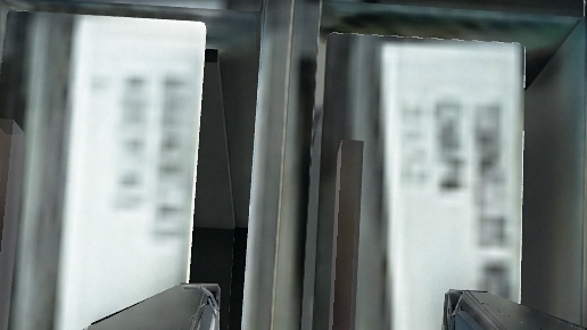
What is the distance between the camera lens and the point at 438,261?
0.114m

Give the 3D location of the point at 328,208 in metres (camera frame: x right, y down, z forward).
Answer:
(0.003, 0.004, 0.115)

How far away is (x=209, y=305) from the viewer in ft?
0.314

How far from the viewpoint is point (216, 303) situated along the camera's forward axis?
0.100m

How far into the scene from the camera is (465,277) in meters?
0.114

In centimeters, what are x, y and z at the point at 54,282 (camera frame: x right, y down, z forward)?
(-2.3, 1.1, 11.2)

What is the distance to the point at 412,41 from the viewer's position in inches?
4.67

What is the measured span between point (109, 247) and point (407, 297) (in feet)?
0.096

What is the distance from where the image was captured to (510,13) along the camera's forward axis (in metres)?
0.118

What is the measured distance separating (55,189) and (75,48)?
1.4 cm

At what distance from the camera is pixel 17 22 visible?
118mm

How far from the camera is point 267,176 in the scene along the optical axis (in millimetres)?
112

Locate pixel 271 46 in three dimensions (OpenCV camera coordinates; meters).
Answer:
(-0.002, -0.012, 0.115)

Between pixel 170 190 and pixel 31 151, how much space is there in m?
0.014

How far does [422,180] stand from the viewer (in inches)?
4.55
